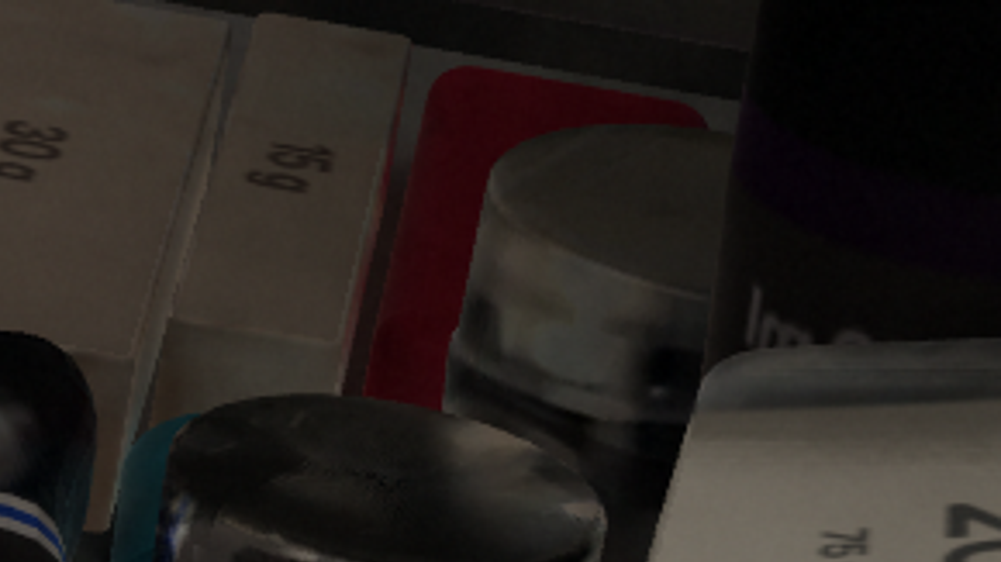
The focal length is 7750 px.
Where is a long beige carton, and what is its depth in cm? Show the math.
Pixel: (281, 322)
Edge pixels: (197, 214), (372, 254)
Size in the image = sqrt((372 - 197)^2 + (254 - 214)^2) = 180 px
Actual size: about 2.3 cm
Depth = focal length * actual size / size in the image = 7750 * 2.3 / 180 = 99.0 cm
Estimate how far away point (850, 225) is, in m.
0.80
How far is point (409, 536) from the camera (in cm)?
84.0
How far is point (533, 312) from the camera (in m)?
0.88
